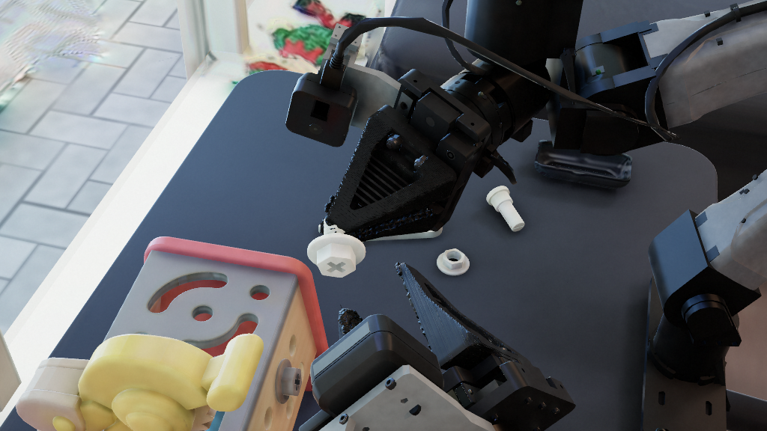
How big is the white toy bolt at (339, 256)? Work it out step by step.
True size ~ 2.9 cm
Edges: (313, 240), (355, 266)
Size in the image = sqrt((355 - 313)**2 + (266 - 240)**2) = 49 px
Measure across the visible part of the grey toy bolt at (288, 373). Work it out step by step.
True size ~ 3.1 cm
Edges: (288, 359), (288, 399)
Size in the image = 399 - 359 = 40 px
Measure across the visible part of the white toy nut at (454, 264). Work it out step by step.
True size ~ 3.0 cm
Edges: (443, 252), (463, 273)
Size in the image = sqrt((463 - 443)**2 + (273 - 252)**2) = 29 px
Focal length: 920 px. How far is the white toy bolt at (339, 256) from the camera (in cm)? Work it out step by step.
Depth = focal length * true size / size in the image = 920 * 2.9 / 49 = 54.4 cm
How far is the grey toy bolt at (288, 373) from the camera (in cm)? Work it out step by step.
Depth = focal length * true size / size in the image = 920 * 3.1 / 40 = 71.3 cm
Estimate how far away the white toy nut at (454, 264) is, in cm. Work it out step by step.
Depth = focal length * true size / size in the image = 920 * 3.0 / 29 = 95.2 cm
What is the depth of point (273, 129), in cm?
111.7
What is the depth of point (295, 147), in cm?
109.4
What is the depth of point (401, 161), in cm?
56.8
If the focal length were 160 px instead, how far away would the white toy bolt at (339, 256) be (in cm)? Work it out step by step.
Depth = focal length * true size / size in the image = 160 * 2.9 / 49 = 9.5 cm
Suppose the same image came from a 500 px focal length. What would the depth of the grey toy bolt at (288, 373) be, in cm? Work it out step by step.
Depth = focal length * true size / size in the image = 500 * 3.1 / 40 = 38.8 cm
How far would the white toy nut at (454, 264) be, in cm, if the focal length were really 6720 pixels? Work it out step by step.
Depth = focal length * true size / size in the image = 6720 * 3.0 / 29 = 695.2 cm
